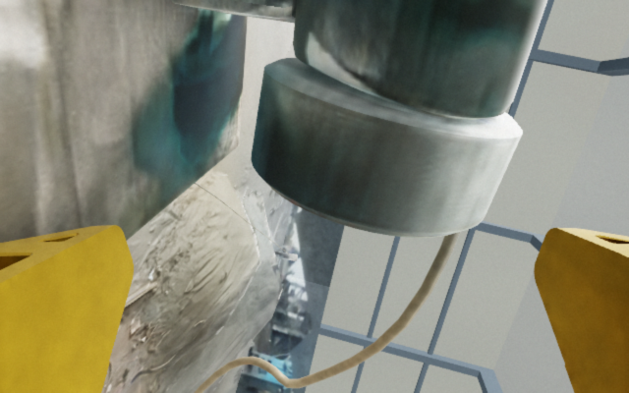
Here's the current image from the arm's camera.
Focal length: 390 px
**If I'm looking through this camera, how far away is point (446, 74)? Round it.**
4 in

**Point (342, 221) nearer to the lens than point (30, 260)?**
no

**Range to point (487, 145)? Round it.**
4 in

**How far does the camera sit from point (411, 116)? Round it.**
4 in

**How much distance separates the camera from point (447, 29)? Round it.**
3 in

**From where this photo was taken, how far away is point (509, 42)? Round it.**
4 in

